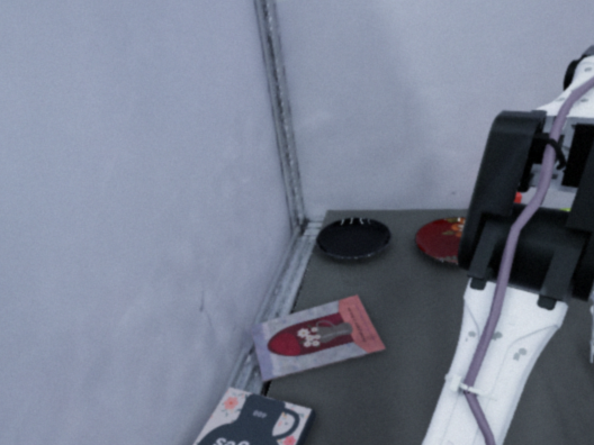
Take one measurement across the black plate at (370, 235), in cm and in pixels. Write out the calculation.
True span ≈ 15.0 cm
Edges: (316, 239), (391, 239)
Apparent span = 391 - 316 = 75 px
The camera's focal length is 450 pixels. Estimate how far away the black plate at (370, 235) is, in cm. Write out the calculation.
Depth = focal length × true span / apparent span = 450 × 15.0 / 75 = 90.0 cm
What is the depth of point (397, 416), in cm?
59.8
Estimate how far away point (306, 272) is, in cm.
88.4
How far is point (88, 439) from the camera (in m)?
0.465
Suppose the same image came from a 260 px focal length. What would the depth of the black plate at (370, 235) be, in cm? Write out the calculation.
Depth = focal length × true span / apparent span = 260 × 15.0 / 75 = 52.0 cm
